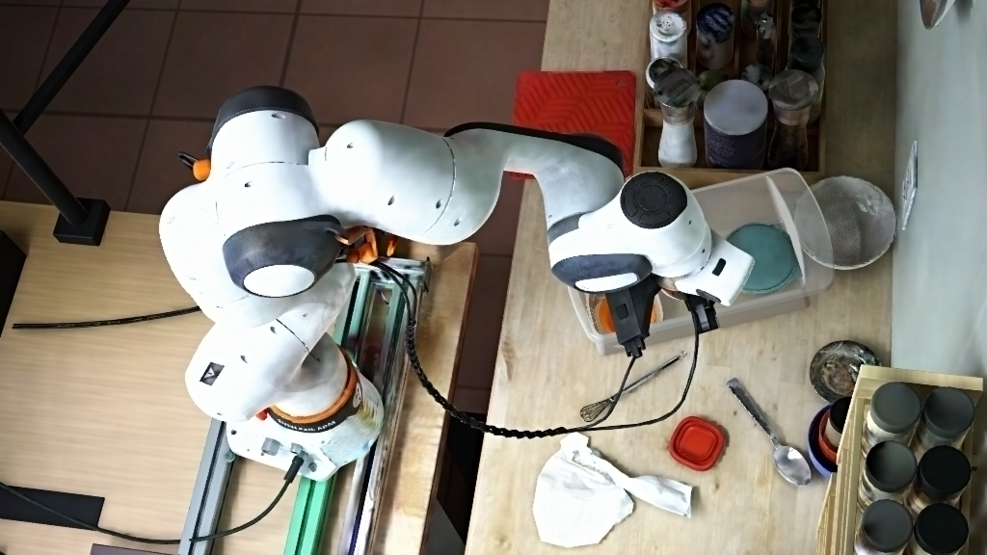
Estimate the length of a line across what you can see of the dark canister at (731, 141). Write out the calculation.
Physical span: about 8.3 cm
Edge pixels: (705, 141), (765, 143)
Span in pixels = sqrt((765 - 705)^2 + (143 - 141)^2) = 60 px
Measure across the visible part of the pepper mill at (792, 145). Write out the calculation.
Physical span: about 5.2 cm
Edge pixels: (770, 145), (807, 146)
Span in pixels = sqrt((807 - 770)^2 + (146 - 145)^2) = 37 px
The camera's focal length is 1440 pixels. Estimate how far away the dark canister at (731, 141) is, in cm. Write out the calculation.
Depth = focal length * physical span / span in pixels = 1440 * 8.3 / 60 = 199.2 cm
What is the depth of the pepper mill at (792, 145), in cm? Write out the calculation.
Depth = focal length * physical span / span in pixels = 1440 * 5.2 / 37 = 202.4 cm
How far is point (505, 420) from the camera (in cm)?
198.9
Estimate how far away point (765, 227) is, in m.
2.05
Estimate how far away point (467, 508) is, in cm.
243.6
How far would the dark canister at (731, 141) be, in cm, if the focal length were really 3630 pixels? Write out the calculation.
Depth = focal length * physical span / span in pixels = 3630 * 8.3 / 60 = 502.2 cm
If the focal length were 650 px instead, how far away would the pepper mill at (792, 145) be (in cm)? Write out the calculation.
Depth = focal length * physical span / span in pixels = 650 * 5.2 / 37 = 91.4 cm
